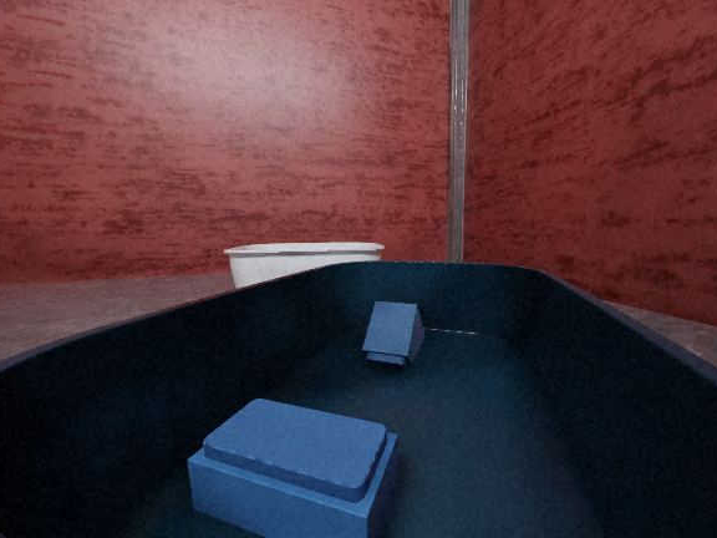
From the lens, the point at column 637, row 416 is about 69 mm away.
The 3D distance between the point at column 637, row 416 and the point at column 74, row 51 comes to 889 mm.
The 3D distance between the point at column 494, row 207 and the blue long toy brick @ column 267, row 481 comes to 684 mm.
